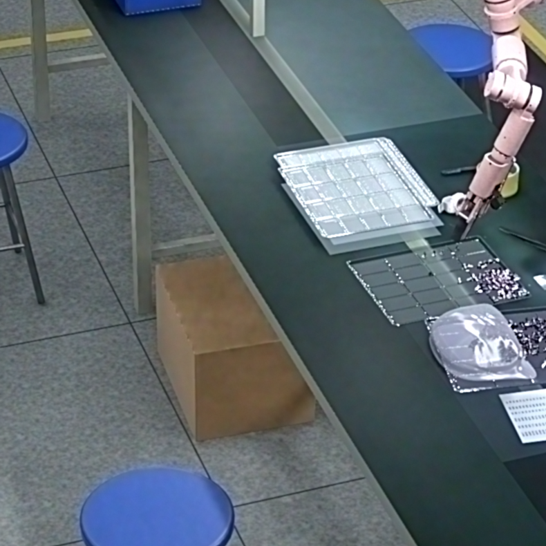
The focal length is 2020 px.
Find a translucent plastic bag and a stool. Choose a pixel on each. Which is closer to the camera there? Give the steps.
Translucent plastic bag: at (455, 342), depth ≈ 383.4 cm
Stool: at (16, 147), depth ≈ 513.9 cm
Compare the depths: 383.4 < 513.9
Closer: translucent plastic bag
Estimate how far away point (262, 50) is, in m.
4.98
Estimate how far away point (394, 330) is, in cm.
394.5
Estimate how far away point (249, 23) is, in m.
5.10
